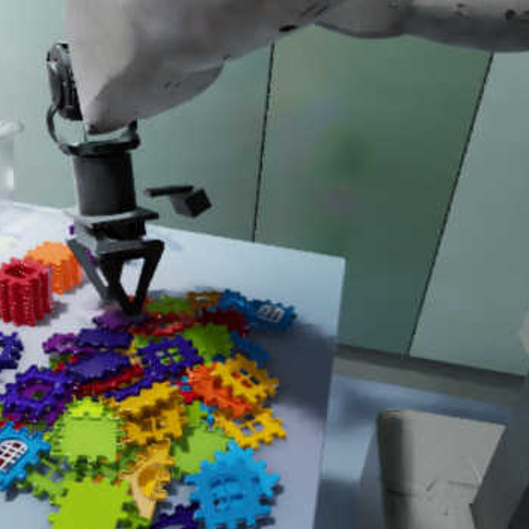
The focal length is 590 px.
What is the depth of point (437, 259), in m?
1.247
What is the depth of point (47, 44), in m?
1.204
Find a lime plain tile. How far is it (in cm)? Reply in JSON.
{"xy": [94, 510], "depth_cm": 40.7}
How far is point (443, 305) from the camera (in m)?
1.295
